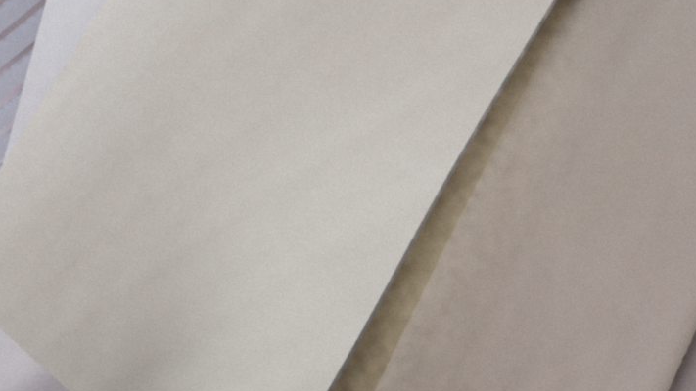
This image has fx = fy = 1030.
Depth to the spot at pixel <288, 230>, please. Use a full sentence.
Answer: The picture puts the spot at pixel <288, 230> at a depth of 23.8 cm.
What is the Euclidean distance between the spot at pixel <288, 230> and the spot at pixel <607, 108>? Use a full sentence.
Answer: The distance of the spot at pixel <288, 230> from the spot at pixel <607, 108> is about 7.9 cm.
how far is the spot at pixel <679, 57> from the spot at pixel <307, 315> in real life
Use a full sentence.
Answer: A straight line from the spot at pixel <307, 315> to the spot at pixel <679, 57> would be 10.9 cm long.
What is the true 3D distance from the spot at pixel <550, 254> to the spot at pixel <509, 351>? Use a full sentence.
Answer: The Euclidean distance from the spot at pixel <550, 254> to the spot at pixel <509, 351> measures 2.4 cm.
